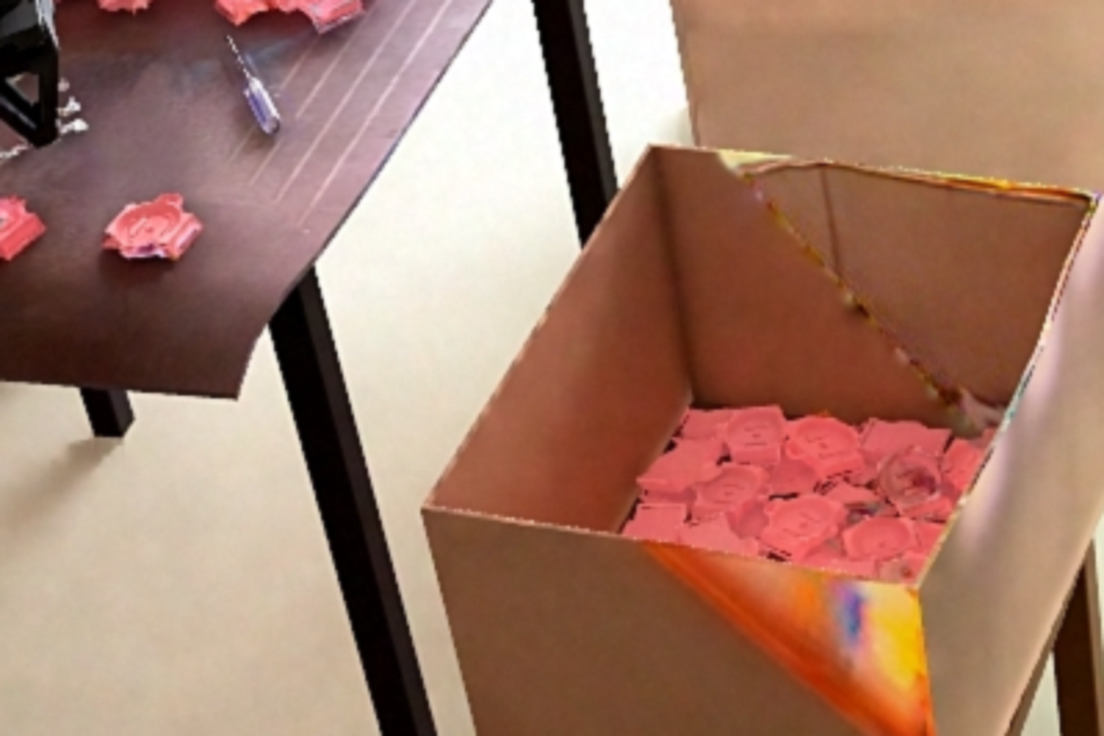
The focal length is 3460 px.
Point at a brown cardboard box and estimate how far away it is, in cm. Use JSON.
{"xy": [906, 327], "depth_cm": 238.5}
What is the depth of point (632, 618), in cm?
213.5
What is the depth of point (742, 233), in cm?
239.8
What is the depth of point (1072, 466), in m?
2.258
